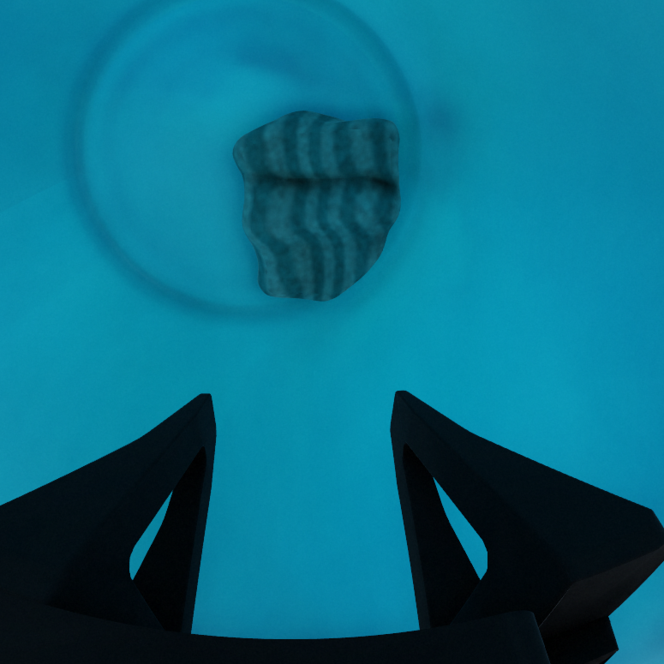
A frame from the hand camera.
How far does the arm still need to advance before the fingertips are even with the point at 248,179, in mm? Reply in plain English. The axial distance from the jaws to the point at 248,179 is 166 mm.
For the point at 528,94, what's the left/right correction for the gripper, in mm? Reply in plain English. Laterally, the point at 528,94 lies away from the gripper tips by 71 mm to the right.
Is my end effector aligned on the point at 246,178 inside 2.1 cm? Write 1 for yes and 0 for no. 0
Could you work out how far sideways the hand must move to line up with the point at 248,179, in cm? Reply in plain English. Measured left/right from the fingertips, the point at 248,179 sits 2.9 cm to the left.
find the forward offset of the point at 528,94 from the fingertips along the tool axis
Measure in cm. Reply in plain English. Only counting the approach direction, the point at 528,94 is forward of the fingertip plane by 3.9 cm.
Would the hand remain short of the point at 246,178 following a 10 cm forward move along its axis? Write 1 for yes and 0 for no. 1
